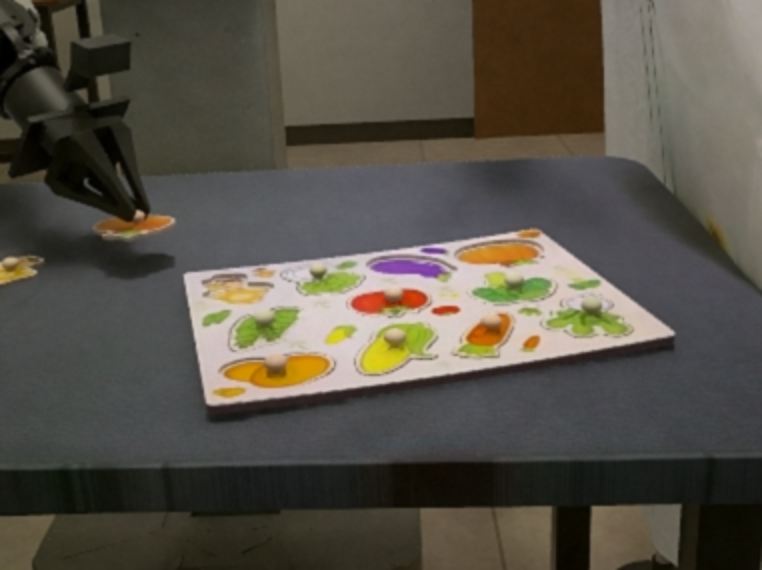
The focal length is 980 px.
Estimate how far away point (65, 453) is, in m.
0.540
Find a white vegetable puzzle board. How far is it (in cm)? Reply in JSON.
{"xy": [441, 281], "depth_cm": 74.3}
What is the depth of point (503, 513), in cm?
171.1
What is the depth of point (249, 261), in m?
0.818
